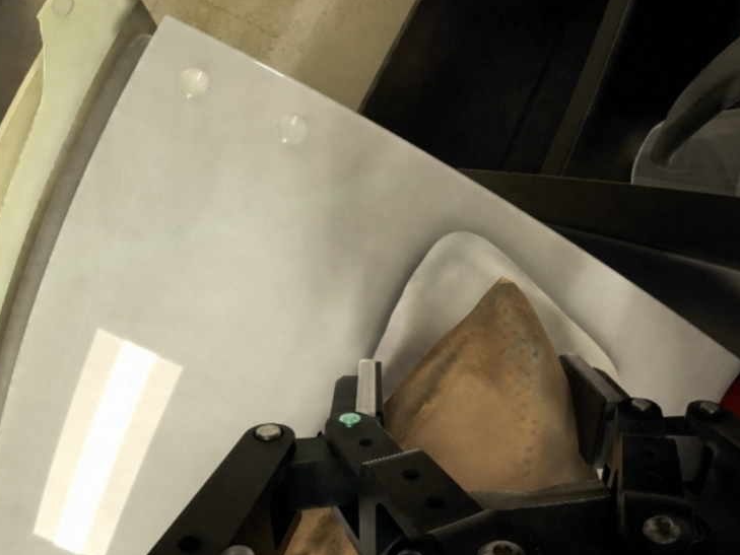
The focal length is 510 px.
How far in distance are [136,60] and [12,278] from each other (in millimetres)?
84

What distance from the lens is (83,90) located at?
5.33 inches

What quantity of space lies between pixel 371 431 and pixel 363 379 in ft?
0.103

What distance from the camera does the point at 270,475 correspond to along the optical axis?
0.314 feet

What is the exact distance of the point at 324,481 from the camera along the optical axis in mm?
109

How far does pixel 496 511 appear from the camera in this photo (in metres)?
0.073

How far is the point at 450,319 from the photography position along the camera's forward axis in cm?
17.5

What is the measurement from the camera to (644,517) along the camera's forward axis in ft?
0.219

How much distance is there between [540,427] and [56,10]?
190 millimetres

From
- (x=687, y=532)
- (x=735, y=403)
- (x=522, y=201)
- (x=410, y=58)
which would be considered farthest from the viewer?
(x=410, y=58)

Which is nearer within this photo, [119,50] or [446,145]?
[119,50]

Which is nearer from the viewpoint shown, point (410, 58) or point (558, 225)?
point (558, 225)

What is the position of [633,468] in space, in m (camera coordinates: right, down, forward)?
(0.049, 0.037, 0.084)

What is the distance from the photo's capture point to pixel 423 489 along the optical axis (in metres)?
0.083

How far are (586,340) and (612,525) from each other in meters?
0.126

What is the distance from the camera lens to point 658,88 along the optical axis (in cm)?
32.7

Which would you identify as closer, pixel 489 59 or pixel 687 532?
pixel 687 532

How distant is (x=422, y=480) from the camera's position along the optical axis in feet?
0.280

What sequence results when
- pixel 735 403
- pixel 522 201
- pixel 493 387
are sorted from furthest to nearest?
pixel 522 201, pixel 735 403, pixel 493 387

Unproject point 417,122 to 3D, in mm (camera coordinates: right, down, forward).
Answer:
(93, -300, 957)

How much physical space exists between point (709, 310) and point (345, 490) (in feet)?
0.844

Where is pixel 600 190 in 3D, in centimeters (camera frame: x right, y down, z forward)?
(11.7, -4.2, 23.9)

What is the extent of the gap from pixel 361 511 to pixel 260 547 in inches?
0.84
